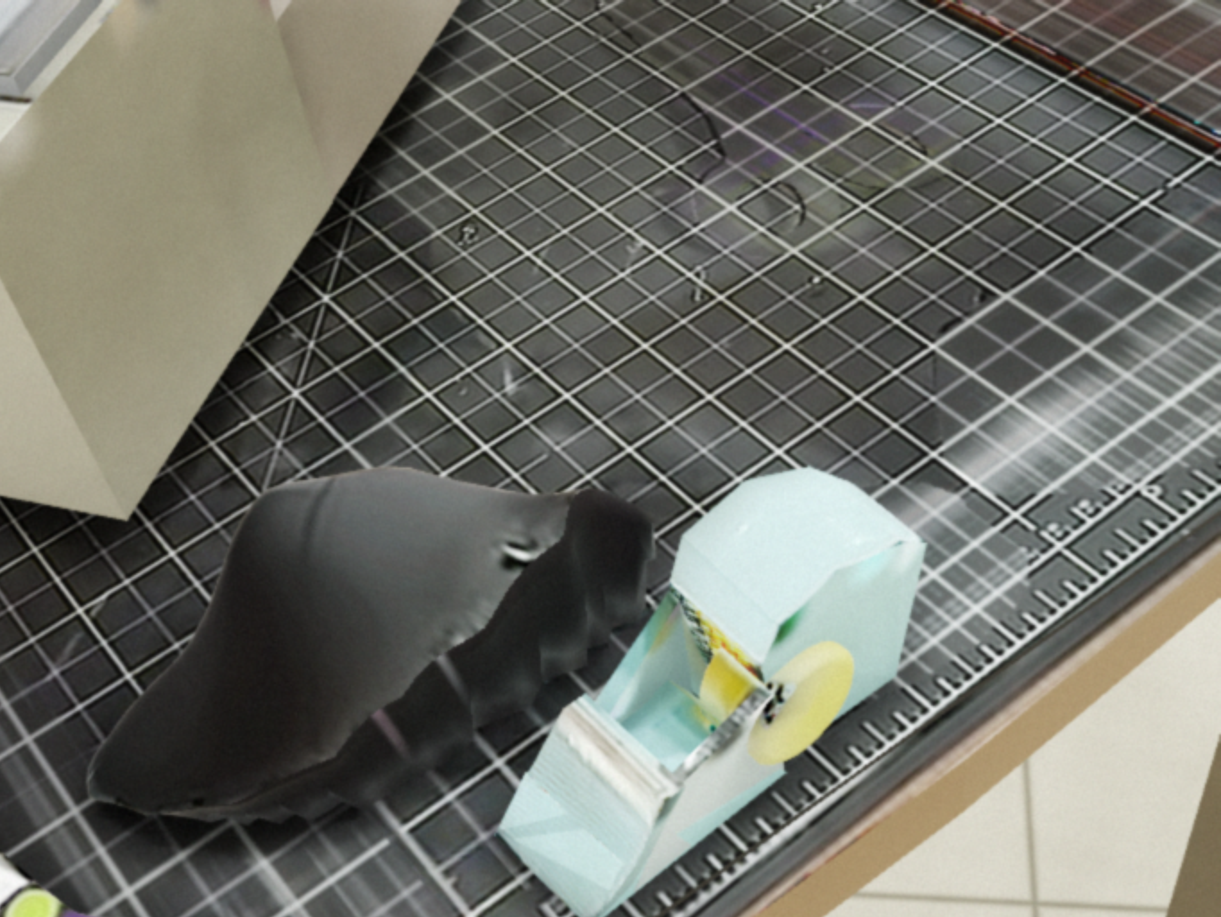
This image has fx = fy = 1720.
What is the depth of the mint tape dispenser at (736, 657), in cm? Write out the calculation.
Physical size ≈ 9.9 cm
Endpoints: (528, 866), (886, 508)
Size in pixels = √((886 - 528)² + (866 - 508)²) = 506 px
Distance from the camera = focal length · physical size / size in pixels = 1720 · 9.9 / 506 = 33.7 cm
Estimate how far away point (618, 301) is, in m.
0.446
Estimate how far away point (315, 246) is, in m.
0.478
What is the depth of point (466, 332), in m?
0.447
